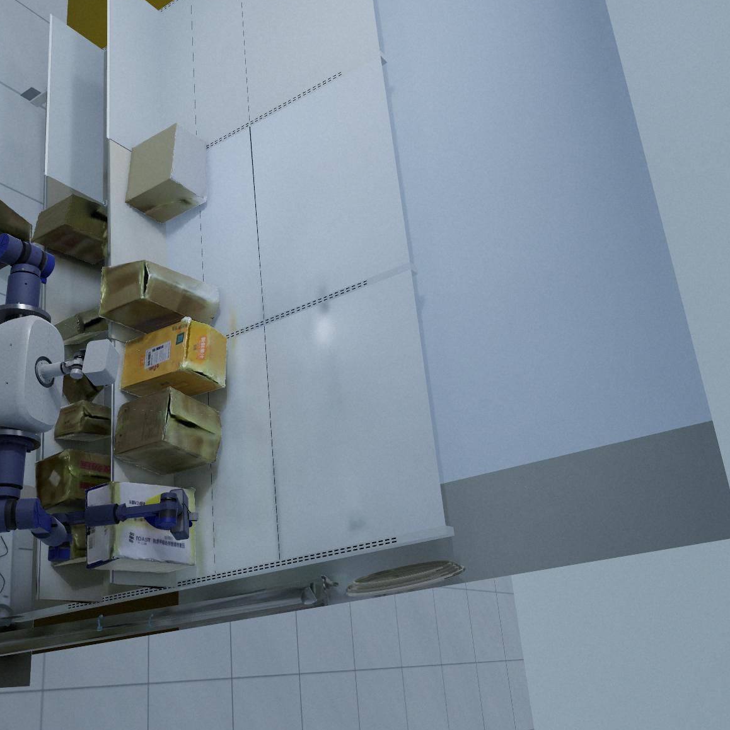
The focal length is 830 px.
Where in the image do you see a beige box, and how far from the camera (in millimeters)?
(176, 175), 3322 millimeters

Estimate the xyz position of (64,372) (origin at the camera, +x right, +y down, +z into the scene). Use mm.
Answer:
(-855, 22, 2362)

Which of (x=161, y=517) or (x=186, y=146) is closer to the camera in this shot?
(x=161, y=517)

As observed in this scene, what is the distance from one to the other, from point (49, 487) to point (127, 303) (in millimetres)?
762

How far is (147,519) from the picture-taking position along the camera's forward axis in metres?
2.790

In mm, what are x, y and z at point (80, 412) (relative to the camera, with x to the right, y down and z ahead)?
(-1122, 187, 3267)

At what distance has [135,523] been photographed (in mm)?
2807

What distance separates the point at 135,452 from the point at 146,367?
317mm

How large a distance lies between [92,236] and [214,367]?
37.57 inches

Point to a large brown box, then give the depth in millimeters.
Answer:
(162,304), 3056 millimeters

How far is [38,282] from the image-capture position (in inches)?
98.67

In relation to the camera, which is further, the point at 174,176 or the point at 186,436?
the point at 174,176

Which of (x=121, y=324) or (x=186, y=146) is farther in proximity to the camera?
(x=186, y=146)

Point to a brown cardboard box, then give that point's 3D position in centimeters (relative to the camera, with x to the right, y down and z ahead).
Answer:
(149, 432), at (-75.9, 23.6, 291.6)

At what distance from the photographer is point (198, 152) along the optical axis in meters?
3.482

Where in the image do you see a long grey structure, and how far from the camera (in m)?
(113,621), 3.104 m

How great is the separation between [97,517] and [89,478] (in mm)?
619

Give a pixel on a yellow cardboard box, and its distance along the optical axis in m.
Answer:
(203, 353), 3.006 m

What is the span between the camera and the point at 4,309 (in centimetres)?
239.4

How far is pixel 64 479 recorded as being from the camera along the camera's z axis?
10.141 ft

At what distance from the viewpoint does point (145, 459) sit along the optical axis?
301.5 centimetres

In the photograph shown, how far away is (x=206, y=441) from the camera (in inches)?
118.66
